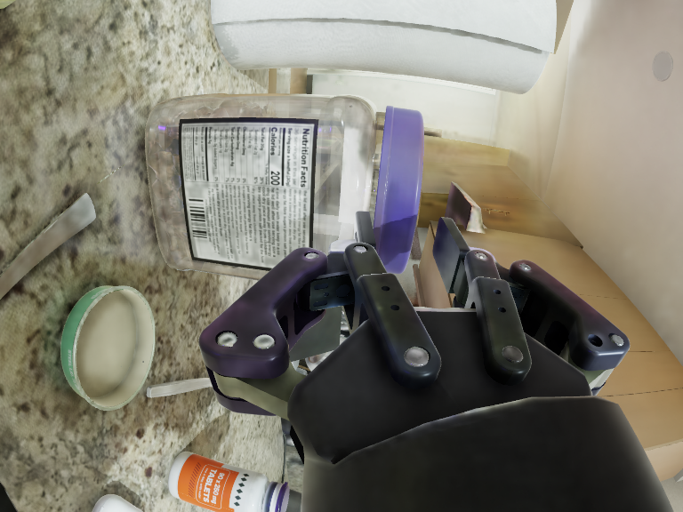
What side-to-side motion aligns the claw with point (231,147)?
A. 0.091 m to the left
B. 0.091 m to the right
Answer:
A
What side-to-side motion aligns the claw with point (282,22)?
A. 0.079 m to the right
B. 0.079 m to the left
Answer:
B
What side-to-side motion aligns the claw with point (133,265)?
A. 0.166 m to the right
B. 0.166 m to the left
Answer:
B
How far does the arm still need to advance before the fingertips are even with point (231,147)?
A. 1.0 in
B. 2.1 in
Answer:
A
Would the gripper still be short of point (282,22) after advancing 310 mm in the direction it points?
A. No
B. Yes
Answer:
A
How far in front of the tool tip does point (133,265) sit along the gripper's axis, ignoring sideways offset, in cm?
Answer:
0.8 cm
